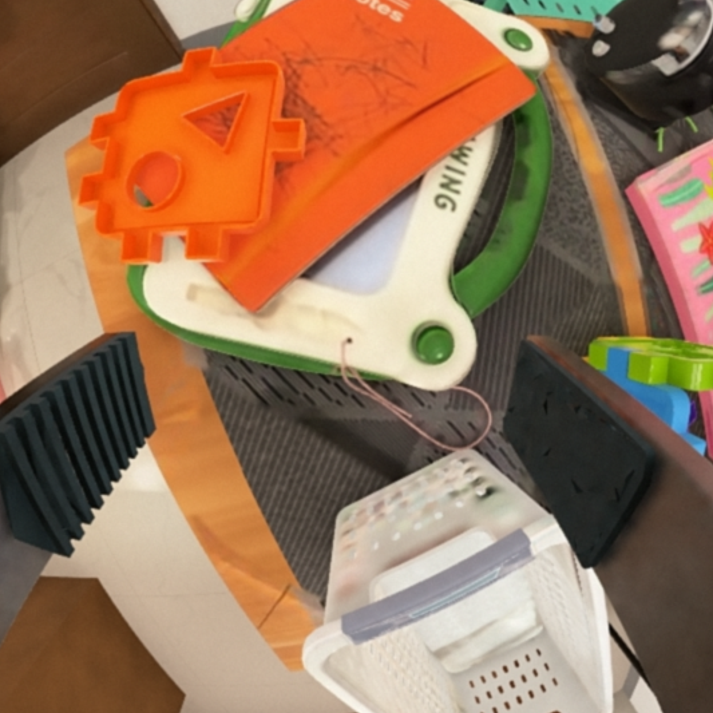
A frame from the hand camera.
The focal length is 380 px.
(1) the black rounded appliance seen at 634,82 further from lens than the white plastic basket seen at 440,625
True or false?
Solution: false
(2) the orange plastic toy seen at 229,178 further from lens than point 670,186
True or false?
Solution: false
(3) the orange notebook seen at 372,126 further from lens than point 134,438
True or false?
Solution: true
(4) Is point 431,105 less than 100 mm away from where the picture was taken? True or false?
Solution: false
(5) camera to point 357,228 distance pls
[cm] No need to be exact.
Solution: Somewhere near 19 cm.
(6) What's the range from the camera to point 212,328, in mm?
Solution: 189 mm from the camera.
